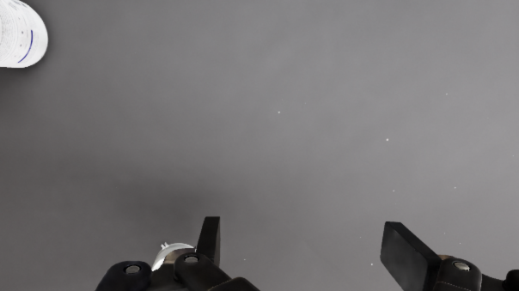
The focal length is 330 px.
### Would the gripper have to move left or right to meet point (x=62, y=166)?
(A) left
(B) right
(A) left

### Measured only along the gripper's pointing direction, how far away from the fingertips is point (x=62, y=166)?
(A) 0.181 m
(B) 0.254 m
(A) 0.181 m

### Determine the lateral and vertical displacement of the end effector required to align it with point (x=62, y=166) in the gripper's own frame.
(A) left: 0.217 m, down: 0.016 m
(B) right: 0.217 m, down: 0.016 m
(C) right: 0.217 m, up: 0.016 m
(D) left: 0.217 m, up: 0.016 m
(A) left: 0.217 m, down: 0.016 m

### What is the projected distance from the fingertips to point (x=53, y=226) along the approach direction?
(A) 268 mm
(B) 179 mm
(B) 179 mm

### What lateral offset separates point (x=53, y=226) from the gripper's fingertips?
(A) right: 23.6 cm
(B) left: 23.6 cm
(B) left: 23.6 cm

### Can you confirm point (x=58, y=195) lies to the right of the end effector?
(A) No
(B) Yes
(A) No

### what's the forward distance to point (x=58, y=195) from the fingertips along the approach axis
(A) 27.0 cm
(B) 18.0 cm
(B) 18.0 cm

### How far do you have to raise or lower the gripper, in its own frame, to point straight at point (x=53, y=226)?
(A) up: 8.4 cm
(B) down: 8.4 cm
(B) down: 8.4 cm

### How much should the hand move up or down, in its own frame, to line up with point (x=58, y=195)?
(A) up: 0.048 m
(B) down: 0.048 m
(B) down: 0.048 m

